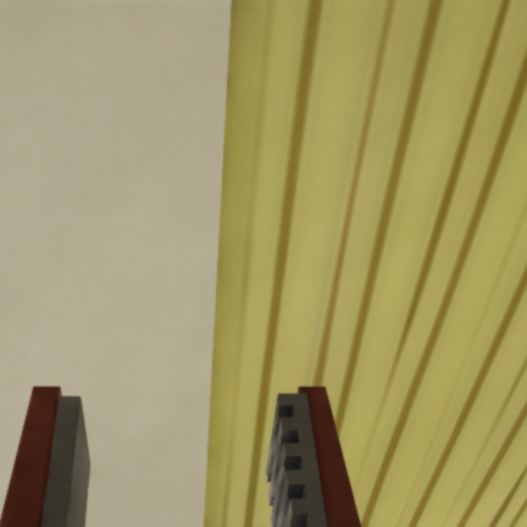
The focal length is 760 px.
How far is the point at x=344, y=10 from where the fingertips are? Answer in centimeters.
About 10 cm from the point at x=344, y=10.
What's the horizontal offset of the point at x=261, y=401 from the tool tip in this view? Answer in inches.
I'd say 1 in right.
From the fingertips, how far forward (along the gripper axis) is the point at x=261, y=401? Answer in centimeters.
Close to 9 cm.
